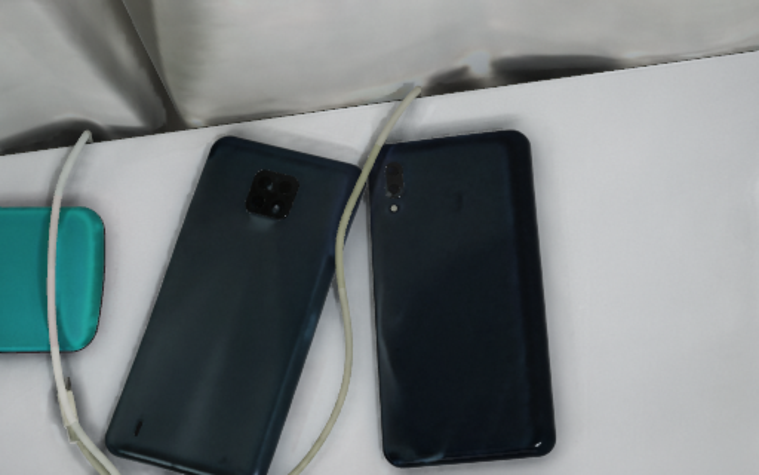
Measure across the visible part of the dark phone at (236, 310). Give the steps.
True size ≈ 7.8 cm
Edges: (160, 285), (314, 336)
Size in the image = sqrt((314 - 160)^2 + (336 - 285)^2) = 162 px
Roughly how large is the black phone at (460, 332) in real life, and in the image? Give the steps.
True size ≈ 15.9 cm
Edges: (444, 136), (471, 462)
Size in the image = sqrt((471 - 444)^2 + (462 - 136)^2) = 327 px
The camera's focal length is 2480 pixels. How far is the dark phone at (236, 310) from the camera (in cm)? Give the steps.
Depth = focal length * true size / size in the image = 2480 * 7.8 / 162 = 119.4 cm
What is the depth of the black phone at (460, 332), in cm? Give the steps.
Depth = focal length * true size / size in the image = 2480 * 15.9 / 327 = 120.6 cm
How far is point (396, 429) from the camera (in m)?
1.15
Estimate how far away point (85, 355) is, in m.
1.18
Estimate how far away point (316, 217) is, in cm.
118.0
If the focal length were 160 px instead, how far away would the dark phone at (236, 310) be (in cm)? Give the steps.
Depth = focal length * true size / size in the image = 160 * 7.8 / 162 = 7.7 cm
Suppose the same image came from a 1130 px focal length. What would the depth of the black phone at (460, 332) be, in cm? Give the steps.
Depth = focal length * true size / size in the image = 1130 * 15.9 / 327 = 54.9 cm
